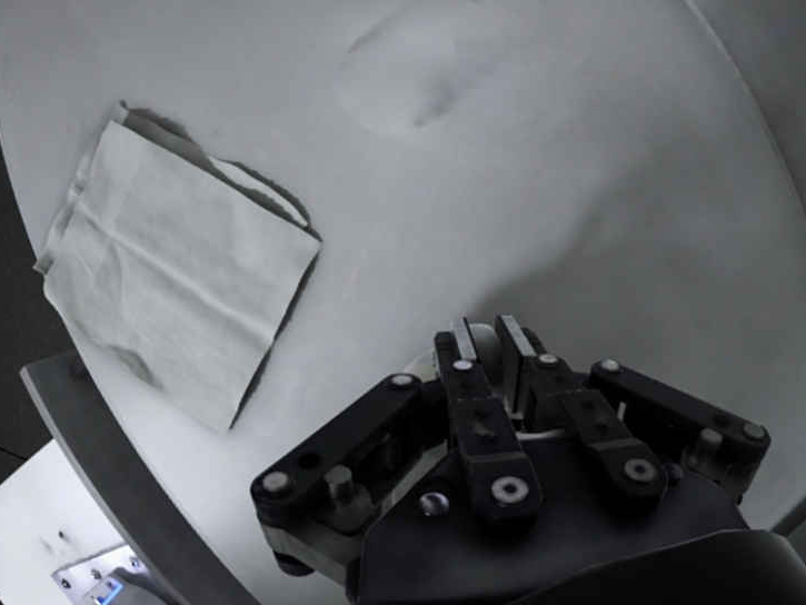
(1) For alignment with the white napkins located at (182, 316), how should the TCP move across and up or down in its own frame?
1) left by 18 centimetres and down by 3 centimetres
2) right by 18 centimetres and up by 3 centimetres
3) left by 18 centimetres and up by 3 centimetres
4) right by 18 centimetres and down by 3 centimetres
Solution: 1)
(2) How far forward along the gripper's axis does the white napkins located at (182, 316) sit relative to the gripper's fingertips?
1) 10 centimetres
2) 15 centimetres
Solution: 1)
